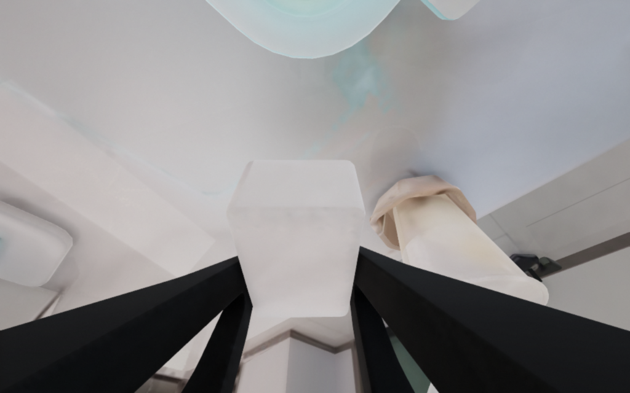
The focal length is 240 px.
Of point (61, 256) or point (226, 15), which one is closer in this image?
point (226, 15)

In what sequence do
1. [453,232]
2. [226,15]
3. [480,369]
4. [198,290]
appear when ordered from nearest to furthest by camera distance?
[480,369]
[198,290]
[226,15]
[453,232]

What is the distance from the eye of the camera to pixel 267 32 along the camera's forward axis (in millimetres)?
80

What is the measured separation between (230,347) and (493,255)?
0.186 m

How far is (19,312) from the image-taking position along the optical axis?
369 millimetres

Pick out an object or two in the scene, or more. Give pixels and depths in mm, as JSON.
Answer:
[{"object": "small white charger cube", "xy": [318, 231], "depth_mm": 57}]

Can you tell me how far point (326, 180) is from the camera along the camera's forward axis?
61 millimetres

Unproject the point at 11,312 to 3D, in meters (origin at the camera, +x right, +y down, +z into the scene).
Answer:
(-0.467, 0.179, 0.365)

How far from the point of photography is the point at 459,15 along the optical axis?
8.3 cm

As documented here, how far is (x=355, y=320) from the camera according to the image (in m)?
0.069

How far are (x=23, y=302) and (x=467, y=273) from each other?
620mm

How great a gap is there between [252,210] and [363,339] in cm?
4.4

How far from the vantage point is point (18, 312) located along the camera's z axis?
36.9 cm

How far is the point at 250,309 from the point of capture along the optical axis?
7.8cm

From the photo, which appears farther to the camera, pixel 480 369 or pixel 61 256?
pixel 61 256

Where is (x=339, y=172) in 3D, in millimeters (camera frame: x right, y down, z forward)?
(7, -7, 64)

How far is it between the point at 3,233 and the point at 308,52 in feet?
1.493

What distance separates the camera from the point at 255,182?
0.060 meters
